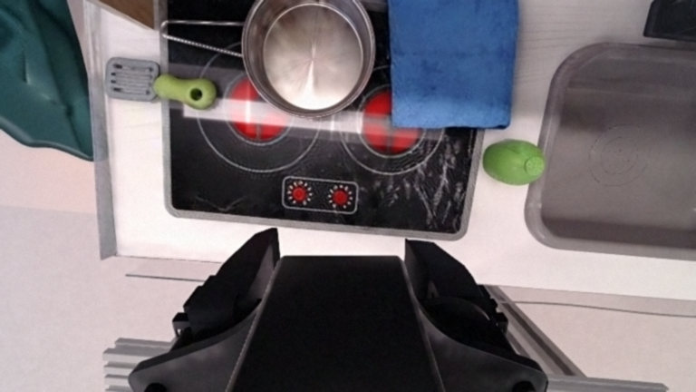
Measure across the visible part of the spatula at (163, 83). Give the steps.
Real size: about 9.5 cm
Edge pixels: (105, 76), (216, 90)
Size in pixels = sqrt((216 - 105)^2 + (90 - 76)^2) = 112 px
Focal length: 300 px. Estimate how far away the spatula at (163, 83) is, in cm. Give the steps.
Depth = focal length * real size / size in pixels = 300 * 9.5 / 112 = 25.4 cm
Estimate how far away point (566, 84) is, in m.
0.253
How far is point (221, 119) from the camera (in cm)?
25.9
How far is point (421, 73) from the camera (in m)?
0.247
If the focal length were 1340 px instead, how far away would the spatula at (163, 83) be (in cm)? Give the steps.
Depth = focal length * real size / size in pixels = 1340 * 9.5 / 112 = 113.7 cm
